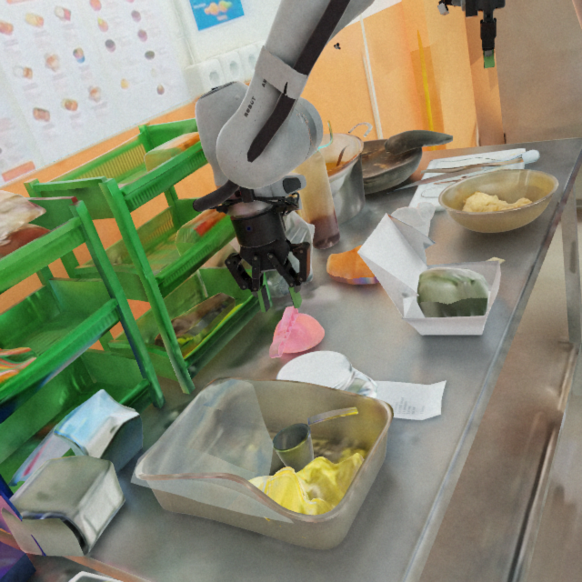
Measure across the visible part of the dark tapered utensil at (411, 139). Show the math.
Physical size ≈ 16.2 cm
Edge pixels: (384, 146), (443, 133)
Size in pixels = √((443 − 384)² + (146 − 133)²) = 60 px
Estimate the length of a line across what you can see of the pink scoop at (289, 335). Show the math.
Physical size ≈ 7.4 cm
Edge pixels: (275, 328), (311, 347)
Size in pixels = √((311 − 275)² + (347 − 328)²) = 41 px
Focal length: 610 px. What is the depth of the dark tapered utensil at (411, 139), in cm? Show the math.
Depth = focal length × physical size / size in pixels = 610 × 16.2 / 60 = 164.7 cm
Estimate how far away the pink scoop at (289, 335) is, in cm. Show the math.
Depth = focal length × physical size / size in pixels = 610 × 7.4 / 41 = 110.1 cm
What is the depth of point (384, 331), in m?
1.03
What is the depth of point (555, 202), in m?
1.31
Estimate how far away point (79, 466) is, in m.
0.79
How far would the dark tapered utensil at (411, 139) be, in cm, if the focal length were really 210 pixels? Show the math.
Depth = focal length × physical size / size in pixels = 210 × 16.2 / 60 = 56.7 cm
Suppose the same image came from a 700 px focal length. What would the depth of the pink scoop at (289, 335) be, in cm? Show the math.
Depth = focal length × physical size / size in pixels = 700 × 7.4 / 41 = 126.3 cm
